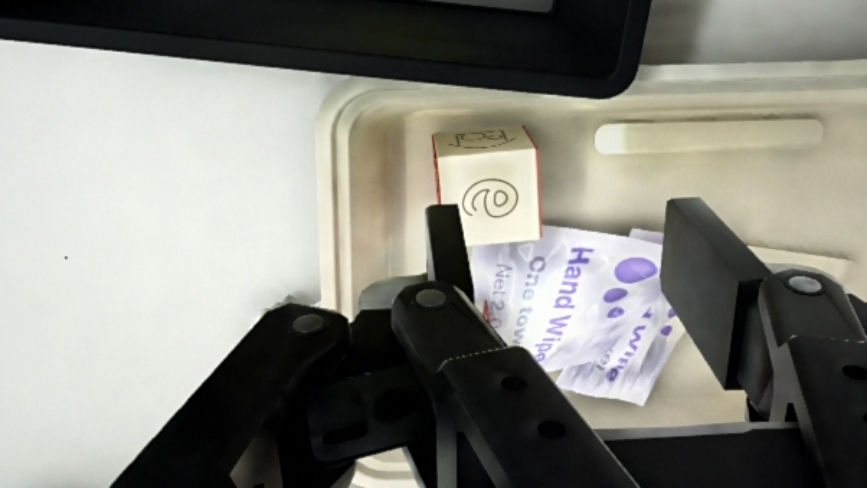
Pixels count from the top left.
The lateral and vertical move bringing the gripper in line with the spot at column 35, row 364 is 0.163 m left and 0.095 m down.
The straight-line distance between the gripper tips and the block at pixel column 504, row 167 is 0.073 m.
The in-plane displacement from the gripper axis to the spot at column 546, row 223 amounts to 0.018 m right and 0.041 m down.
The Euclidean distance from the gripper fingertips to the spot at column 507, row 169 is 0.073 m.
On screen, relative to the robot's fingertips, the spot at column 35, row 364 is lower.
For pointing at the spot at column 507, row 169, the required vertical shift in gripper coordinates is down.
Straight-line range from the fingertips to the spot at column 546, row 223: 0.111 m.
